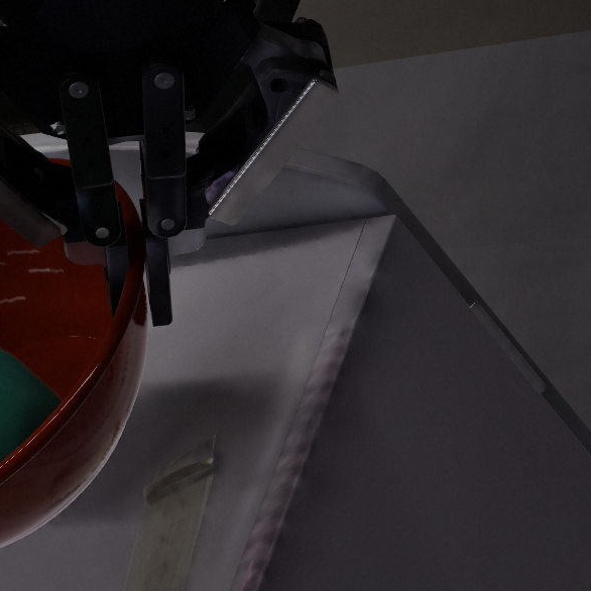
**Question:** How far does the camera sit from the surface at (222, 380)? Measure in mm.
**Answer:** 1229 millimeters

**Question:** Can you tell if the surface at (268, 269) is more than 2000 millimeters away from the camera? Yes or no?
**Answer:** no

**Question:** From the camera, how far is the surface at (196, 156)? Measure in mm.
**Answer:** 1135 millimeters

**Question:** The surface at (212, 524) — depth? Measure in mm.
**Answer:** 1188 millimeters

